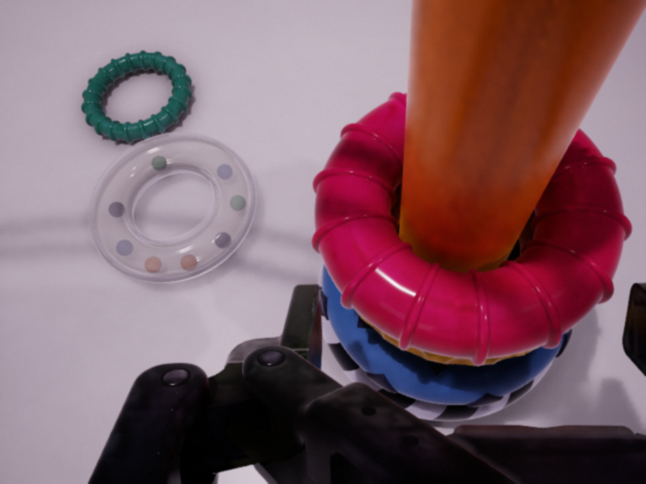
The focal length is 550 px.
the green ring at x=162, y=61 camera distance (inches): 12.5
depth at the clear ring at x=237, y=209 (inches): 10.2
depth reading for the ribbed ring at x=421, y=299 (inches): 5.8
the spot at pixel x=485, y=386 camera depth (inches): 7.4
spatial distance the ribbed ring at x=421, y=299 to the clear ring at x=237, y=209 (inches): 5.3
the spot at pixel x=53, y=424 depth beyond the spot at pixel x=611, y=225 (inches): 3.5
